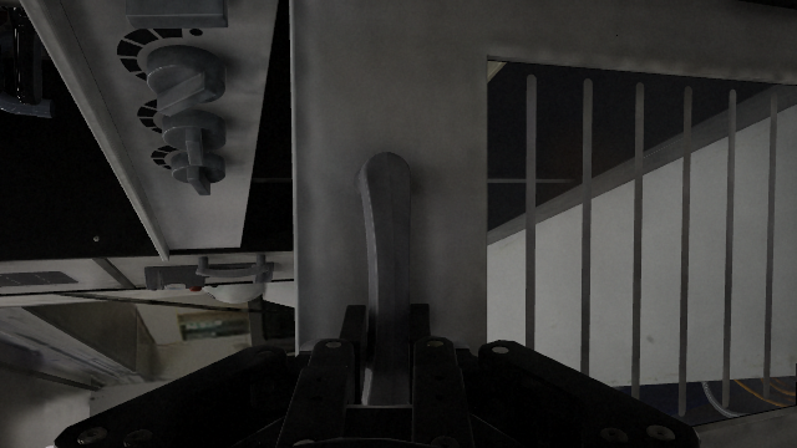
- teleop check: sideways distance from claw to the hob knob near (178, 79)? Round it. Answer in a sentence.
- The arm's lateral step to align the jaws with the hob knob near (178, 79) is 4 inches to the left.
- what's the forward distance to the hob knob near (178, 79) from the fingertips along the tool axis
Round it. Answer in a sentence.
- The fingertips would draw even with the hob knob near (178, 79) after a forward move of 4 inches.
